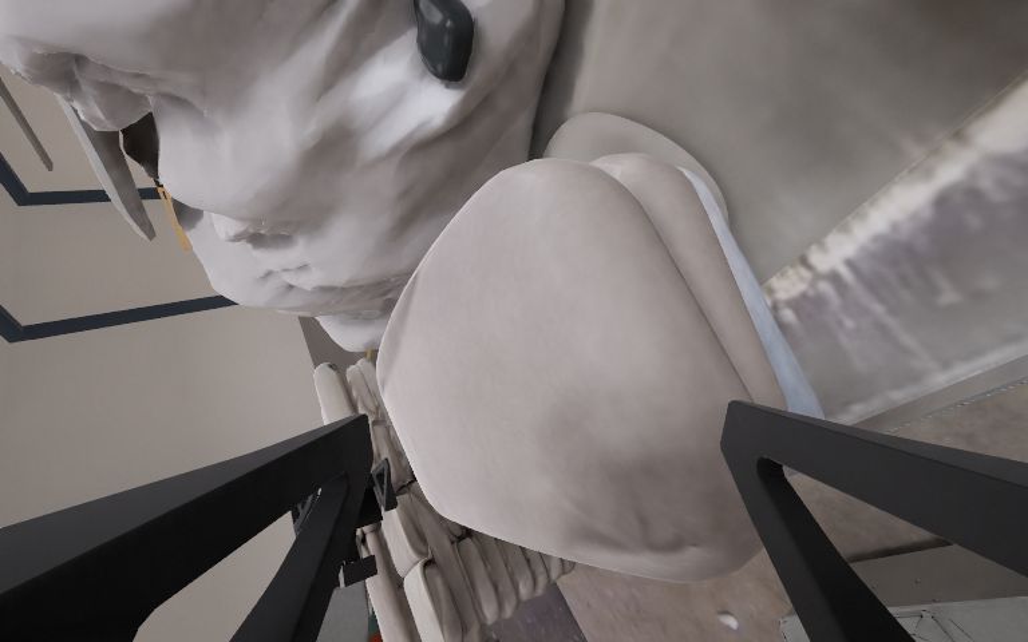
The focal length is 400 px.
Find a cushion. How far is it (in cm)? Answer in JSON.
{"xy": [576, 341], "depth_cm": 16.8}
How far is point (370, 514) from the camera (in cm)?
59.5
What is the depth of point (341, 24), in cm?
24.1
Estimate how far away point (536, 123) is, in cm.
40.9
